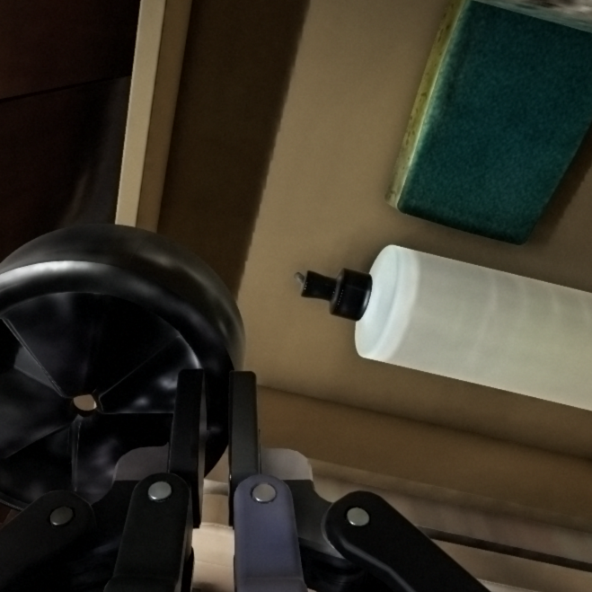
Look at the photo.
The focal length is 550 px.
What's the distance to the point at 394,367 from the camera position? Answer in cm. Roughly is fine. Reply in plain English.
=> Somewhere near 35 cm.
What depth does the camera see the white soap bottle seen at 563,356 at? Answer in cm. Roughly is fine. Reply in plain English.
=> That's 28 cm.
Along the viewing direction, how far away is the point at 471,41? Answer in cm. Roughly is fine. Reply in plain English.
=> Roughly 26 cm.
Work out how far the point at 148,433 is from the camera's viewpoint. Answer in cm. Roughly is fine. Reply in plain English.
=> 16 cm, roughly.
how far away is the point at 21,468 from the camera in this shot
Answer in cm. Roughly is fine. Reply in plain English.
=> 16 cm from the camera.
Would you say the point at 191,19 or the point at 7,270 is farther from the camera? Reply in plain English.
=> The point at 191,19, I'd say.
how far between the point at 394,367 and the white soap bottle seen at 563,356
Answer in cm. Roughly is fine. Reply in plain English.
=> Roughly 10 cm in a straight line.
